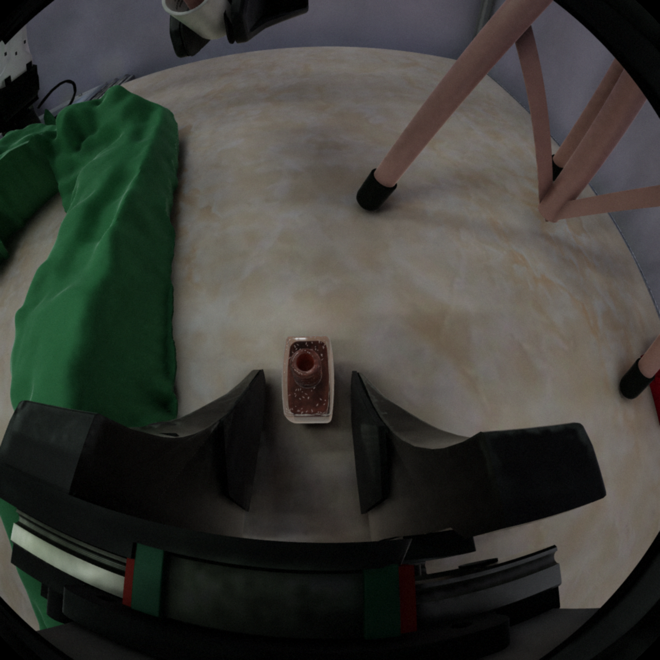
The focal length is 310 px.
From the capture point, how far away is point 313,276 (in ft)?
0.59

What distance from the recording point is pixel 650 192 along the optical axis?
0.09 meters

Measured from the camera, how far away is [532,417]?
14.6 centimetres

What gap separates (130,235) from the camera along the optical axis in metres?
0.14

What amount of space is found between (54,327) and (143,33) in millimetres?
689

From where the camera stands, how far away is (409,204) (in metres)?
0.21

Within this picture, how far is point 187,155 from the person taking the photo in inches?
9.35

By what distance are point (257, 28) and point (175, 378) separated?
16.7 centimetres

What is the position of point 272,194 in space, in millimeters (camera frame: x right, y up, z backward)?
(-42, 100, -210)

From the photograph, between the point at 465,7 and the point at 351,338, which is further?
the point at 465,7

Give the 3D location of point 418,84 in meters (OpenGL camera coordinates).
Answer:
(0.121, 0.334, -0.317)

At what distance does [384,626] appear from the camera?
0.065 feet

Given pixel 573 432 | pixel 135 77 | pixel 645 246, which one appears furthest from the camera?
pixel 135 77

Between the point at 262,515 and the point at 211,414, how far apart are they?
0.246ft

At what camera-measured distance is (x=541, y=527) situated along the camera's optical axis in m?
0.12

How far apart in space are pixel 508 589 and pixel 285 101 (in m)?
0.39

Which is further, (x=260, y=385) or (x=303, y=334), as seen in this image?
(x=303, y=334)
